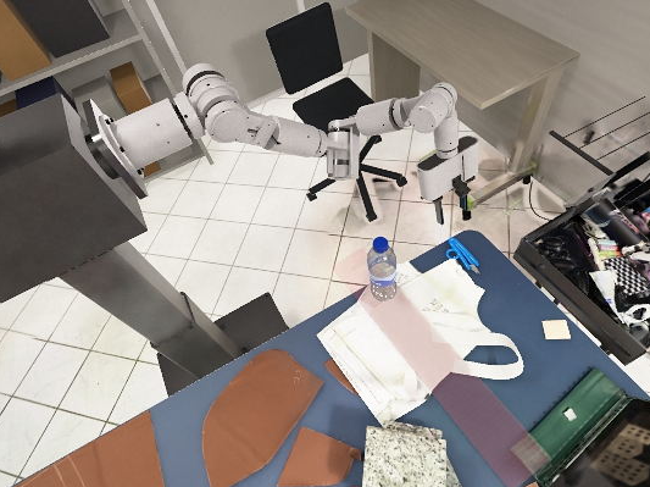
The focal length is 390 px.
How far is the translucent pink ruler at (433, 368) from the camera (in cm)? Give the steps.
Physical span ≈ 9.6 cm
Edges: (422, 379), (454, 351)
Span in pixels = √((454 − 422)² + (379 − 351)²) = 43 px
Depth = focal length × physical span ÷ span in pixels = 390 × 9.6 ÷ 43 = 87.1 cm
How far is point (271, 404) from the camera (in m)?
0.864
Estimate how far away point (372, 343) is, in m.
0.905
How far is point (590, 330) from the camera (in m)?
1.165
